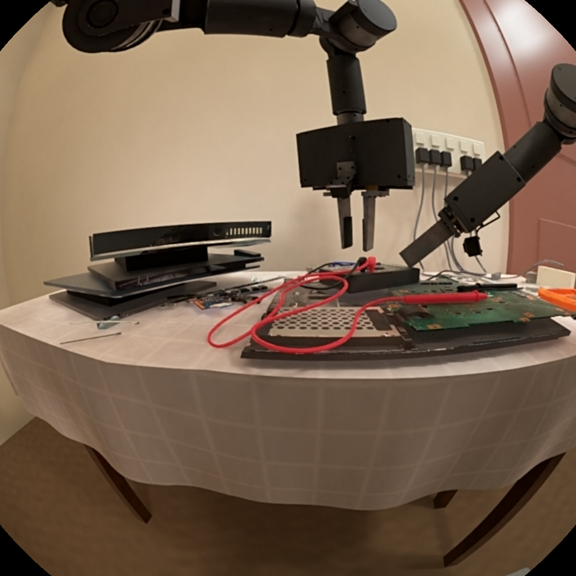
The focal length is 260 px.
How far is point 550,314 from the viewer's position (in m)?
0.152

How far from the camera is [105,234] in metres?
0.210

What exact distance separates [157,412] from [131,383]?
0.106ft

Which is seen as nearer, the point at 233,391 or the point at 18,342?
the point at 233,391

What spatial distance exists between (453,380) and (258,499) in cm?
21.6

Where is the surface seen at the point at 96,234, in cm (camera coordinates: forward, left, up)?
(20.4, 19.2, 5.3)

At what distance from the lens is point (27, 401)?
24.0 centimetres

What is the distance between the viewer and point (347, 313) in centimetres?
21.0

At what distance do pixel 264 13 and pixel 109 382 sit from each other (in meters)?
0.381

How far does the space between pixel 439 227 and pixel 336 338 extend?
0.214 m

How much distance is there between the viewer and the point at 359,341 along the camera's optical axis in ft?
0.539

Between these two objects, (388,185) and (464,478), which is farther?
(388,185)

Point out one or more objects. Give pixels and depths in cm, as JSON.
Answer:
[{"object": "red multimeter probe", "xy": [433, 297], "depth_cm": 21.5}, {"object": "blue circuit board", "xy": [205, 304], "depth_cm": 29.2}]

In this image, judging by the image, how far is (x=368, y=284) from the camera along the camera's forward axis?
277mm

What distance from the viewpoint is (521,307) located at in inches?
7.07

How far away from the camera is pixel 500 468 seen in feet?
0.494

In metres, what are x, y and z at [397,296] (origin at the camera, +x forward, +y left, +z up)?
(0.253, -0.115, -0.009)

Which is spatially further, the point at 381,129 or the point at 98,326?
the point at 381,129
